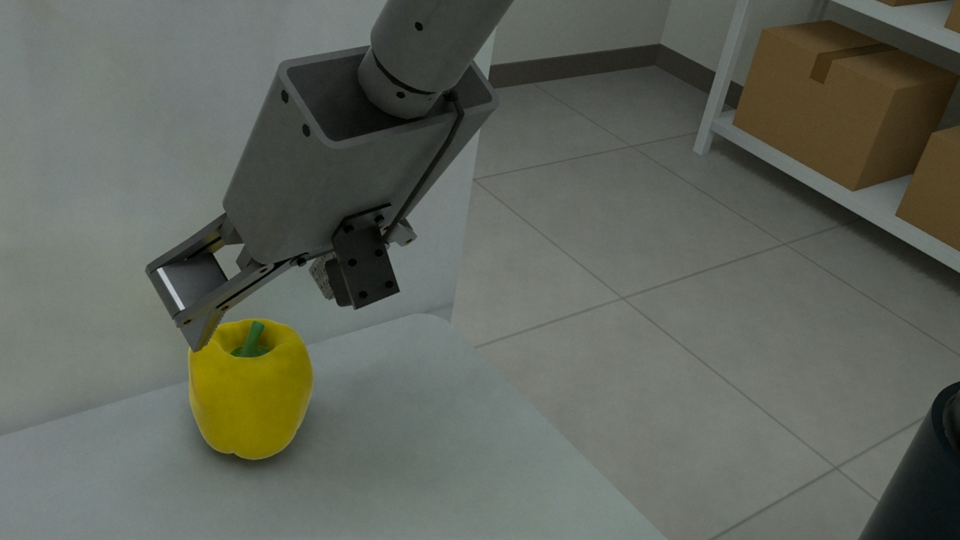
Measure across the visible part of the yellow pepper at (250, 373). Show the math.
Real span ≈ 8.6 cm
Edge pixels: (249, 318), (253, 459)
Span in pixels = sqrt((253 - 249)^2 + (459 - 318)^2) = 141 px
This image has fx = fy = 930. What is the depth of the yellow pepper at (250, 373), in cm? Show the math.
Distance = focal length * real span / span in pixels = 930 * 8.6 / 141 = 56.7 cm
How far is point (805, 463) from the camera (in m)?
1.760
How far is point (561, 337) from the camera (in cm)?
198.2
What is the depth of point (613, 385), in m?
1.871
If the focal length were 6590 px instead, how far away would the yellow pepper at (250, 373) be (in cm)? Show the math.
Distance = focal length * real span / span in pixels = 6590 * 8.6 / 141 = 401.9 cm
